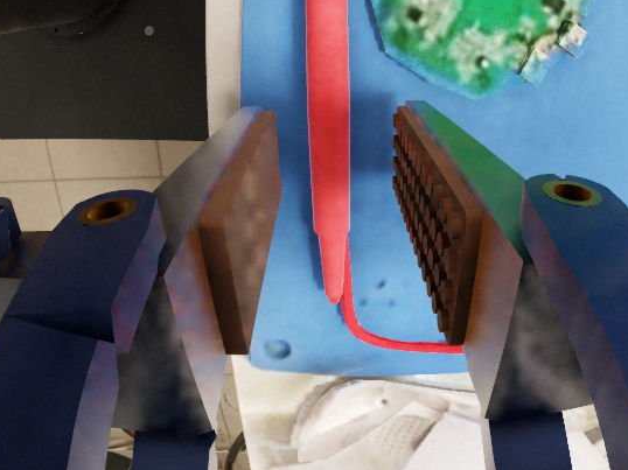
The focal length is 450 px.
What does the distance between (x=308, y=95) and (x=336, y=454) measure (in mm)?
114

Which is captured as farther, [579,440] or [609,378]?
[579,440]

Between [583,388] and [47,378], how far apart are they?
52mm

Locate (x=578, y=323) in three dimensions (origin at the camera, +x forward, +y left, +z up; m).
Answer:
(0.025, -0.017, -0.006)

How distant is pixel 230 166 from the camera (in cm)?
6.4

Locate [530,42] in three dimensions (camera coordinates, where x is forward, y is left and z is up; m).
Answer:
(0.092, -0.052, 0.046)

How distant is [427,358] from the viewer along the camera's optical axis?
144 millimetres

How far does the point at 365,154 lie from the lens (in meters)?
0.11

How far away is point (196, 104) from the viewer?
0.54 metres

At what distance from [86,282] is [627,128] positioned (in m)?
0.13

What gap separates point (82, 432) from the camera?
1.9 cm

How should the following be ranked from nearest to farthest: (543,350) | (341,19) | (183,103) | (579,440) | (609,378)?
(609,378)
(543,350)
(341,19)
(579,440)
(183,103)

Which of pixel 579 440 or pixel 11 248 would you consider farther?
pixel 579 440

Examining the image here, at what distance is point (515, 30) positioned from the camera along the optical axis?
0.299 feet

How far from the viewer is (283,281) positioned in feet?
0.43

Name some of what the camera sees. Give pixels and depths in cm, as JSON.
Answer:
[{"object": "red multimeter probe", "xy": [334, 85], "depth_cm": 9.3}]

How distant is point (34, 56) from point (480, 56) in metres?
0.63

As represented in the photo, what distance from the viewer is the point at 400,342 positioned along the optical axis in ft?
0.46
